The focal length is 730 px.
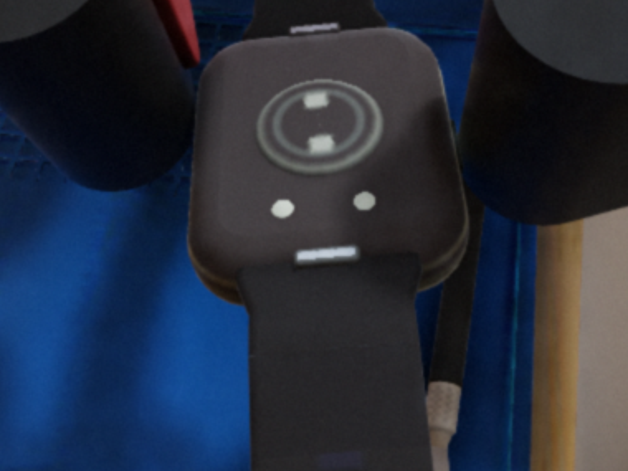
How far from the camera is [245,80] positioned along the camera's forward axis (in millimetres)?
110

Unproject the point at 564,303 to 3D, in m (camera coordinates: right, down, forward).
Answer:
(0.063, 0.017, 0.179)

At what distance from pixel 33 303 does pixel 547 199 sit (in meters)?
0.138

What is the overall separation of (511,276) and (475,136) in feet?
0.297

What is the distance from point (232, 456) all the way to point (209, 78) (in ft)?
0.300

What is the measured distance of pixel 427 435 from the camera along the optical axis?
0.081 m

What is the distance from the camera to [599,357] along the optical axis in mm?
928

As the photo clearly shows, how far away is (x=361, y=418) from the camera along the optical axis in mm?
82

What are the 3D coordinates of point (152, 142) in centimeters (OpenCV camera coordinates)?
(-2.3, -1.3, 10.8)

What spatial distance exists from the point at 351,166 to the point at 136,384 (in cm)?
10.1

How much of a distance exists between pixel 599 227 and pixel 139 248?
939mm

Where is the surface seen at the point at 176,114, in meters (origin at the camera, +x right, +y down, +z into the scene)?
(-0.020, -0.018, 0.110)

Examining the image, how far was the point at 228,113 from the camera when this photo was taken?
0.350 ft

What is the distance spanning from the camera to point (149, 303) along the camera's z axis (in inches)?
7.27

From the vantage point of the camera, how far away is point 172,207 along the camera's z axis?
19.7 centimetres

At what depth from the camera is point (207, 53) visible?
8.76 inches

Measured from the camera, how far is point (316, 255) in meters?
0.092
